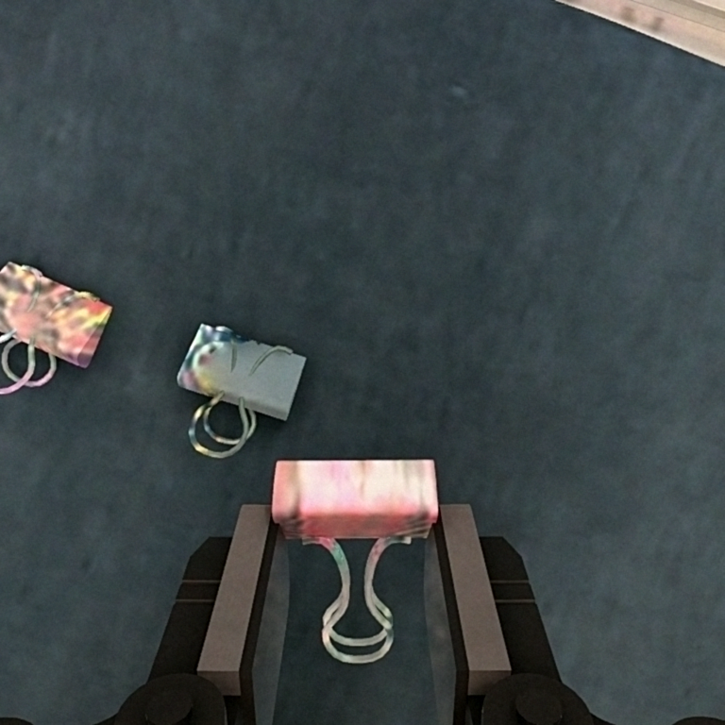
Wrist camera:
pixel (655,355) range from camera	17.4 cm
distance camera to the binder clip at (311,497)	11.4 cm
excess range of pixel (358,3) relative to pixel (453,705)	7.3 cm
pixel (512,378) camera distance	17.4 cm
depth to pixel (577,308)	17.2 cm
pixel (94,364) depth estimate	17.4 cm
